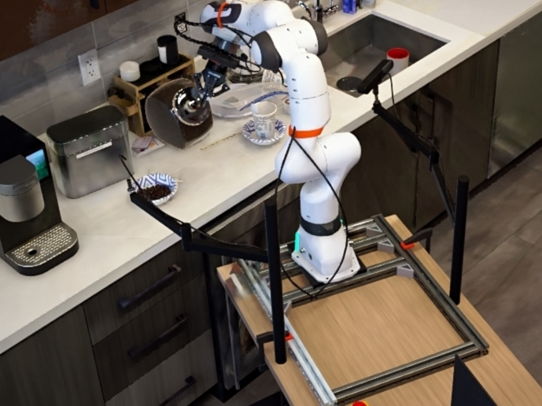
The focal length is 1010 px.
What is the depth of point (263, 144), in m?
3.389
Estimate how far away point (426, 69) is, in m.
3.769
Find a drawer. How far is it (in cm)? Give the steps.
Pixel: (183, 319)
Edges: (98, 374), (207, 296)
Size in pixels = sqrt((207 - 98)^2 + (374 - 296)^2) = 134 px
Actual size ≈ 44.2 cm
Depth = focal length * actual size / size in pixels = 1010 * 44.2 / 134 = 333.1 cm
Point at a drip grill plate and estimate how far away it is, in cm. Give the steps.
Pixel: (46, 245)
Edges: (15, 262), (73, 230)
Size in pixels = sqrt((73 - 15)^2 + (262 - 230)^2) = 66 px
Actual size ≈ 19.8 cm
Depth = focal length * actual size / size in pixels = 1010 * 19.8 / 66 = 303.0 cm
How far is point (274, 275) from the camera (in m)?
2.526
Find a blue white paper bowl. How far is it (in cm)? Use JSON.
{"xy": [250, 131], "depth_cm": 344.8}
